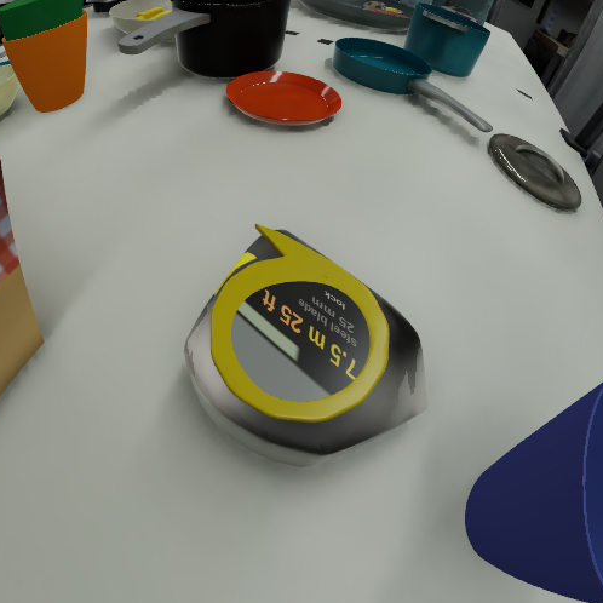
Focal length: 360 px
Q: distance between the tape measure at pixel [328, 348] and the orange cup at pixel [59, 75]?
~305 mm
Could you check if the tape measure at pixel [328, 348] is closer to the camera than 200 mm?
Yes
Which is more close to camera, the dark grey plate at pixel [325, 1] or the orange cup at pixel [59, 75]?
The orange cup
